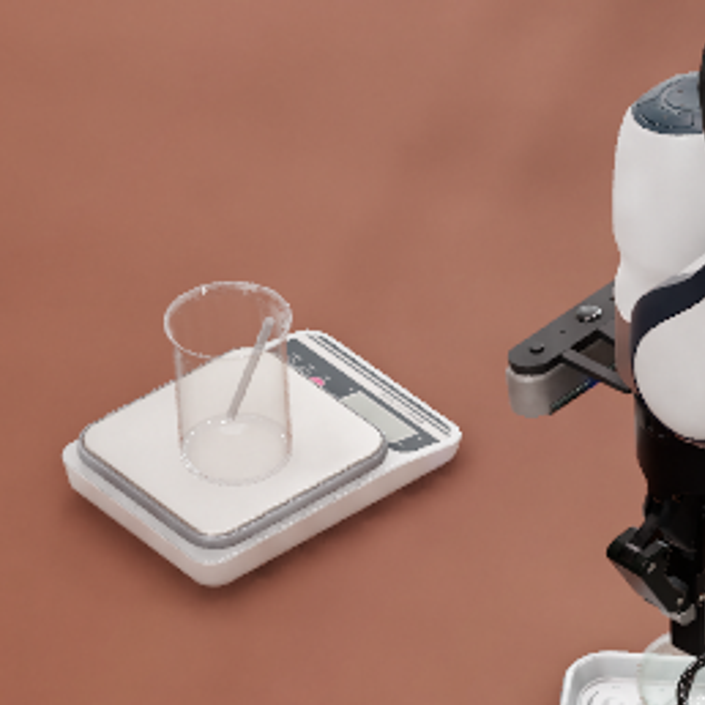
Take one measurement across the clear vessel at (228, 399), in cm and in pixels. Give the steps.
True span ≈ 11.8 cm
Endpoints: (228, 282), (228, 485)
Span in the image = 485 - 282 = 203 px
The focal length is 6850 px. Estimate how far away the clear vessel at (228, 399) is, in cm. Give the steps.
Depth = focal length · true span / span in the image = 6850 · 11.8 / 203 = 398.2 cm
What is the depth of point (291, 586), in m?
3.98
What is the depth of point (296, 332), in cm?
417.2
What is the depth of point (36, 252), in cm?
423.5
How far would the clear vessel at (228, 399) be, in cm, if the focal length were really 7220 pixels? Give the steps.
Depth = focal length · true span / span in the image = 7220 · 11.8 / 203 = 419.7 cm
